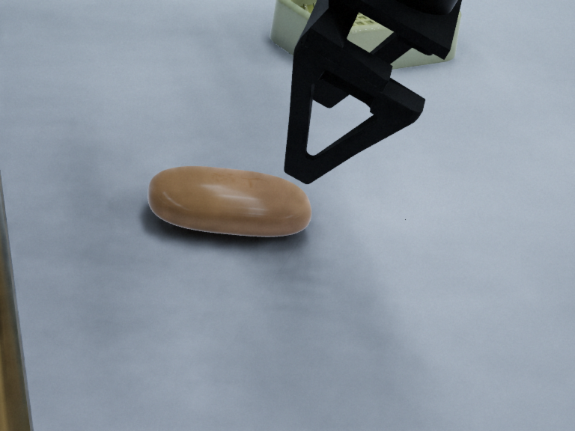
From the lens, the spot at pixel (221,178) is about 947 millimetres away.
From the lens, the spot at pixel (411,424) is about 801 millimetres away.
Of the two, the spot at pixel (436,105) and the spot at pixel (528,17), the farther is the spot at pixel (528,17).
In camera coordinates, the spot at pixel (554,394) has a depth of 840 millimetres.
